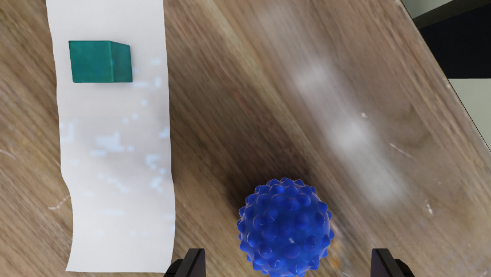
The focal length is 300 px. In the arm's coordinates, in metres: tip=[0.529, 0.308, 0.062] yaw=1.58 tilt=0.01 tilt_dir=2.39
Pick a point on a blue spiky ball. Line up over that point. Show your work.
Blue spiky ball: pixel (269, 236)
Where the gripper would land: (287, 245)
Error right in the image ≈ -0.010 m
Error up in the image ≈ 0.006 m
Image right, in the arm's axes = (cos(yaw), sin(yaw)) = (cos(1.58), sin(1.58)) = (-0.009, 1.000)
Image up, in the arm's axes = (-sin(yaw), cos(yaw)) = (-1.000, -0.009)
Move = error right × image right + error up × image up = -0.010 × (-0.009, 1.000) + 0.006 × (-1.000, -0.009) = (-0.006, -0.010) m
Goal = tip + move = (0.529, 0.308) + (-0.006, -0.010) = (0.523, 0.298) m
Length of the move = √((-0.006)² + (-0.010)²) = 0.012 m
Lined up before moving (within 0.02 m)? 0.012 < 0.02, so yes
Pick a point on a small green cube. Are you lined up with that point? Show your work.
Small green cube: pixel (95, 53)
Where the gripper would land: (287, 245)
Error right in the image ≈ -0.119 m
Error up in the image ≈ 0.109 m
Image right, in the arm's axes = (cos(yaw), sin(yaw)) = (cos(1.58), sin(1.58)) = (-0.009, 1.000)
Image up, in the arm's axes = (-sin(yaw), cos(yaw)) = (-1.000, -0.009)
Move = error right × image right + error up × image up = -0.119 × (-0.009, 1.000) + 0.109 × (-1.000, -0.009) = (-0.108, -0.120) m
Goal = tip + move = (0.529, 0.308) + (-0.108, -0.120) = (0.421, 0.188) m
Length of the move = √((-0.108)² + (-0.120)²) = 0.161 m
Lined up (within 0.02 m)? 0.161 ≥ 0.02, so no
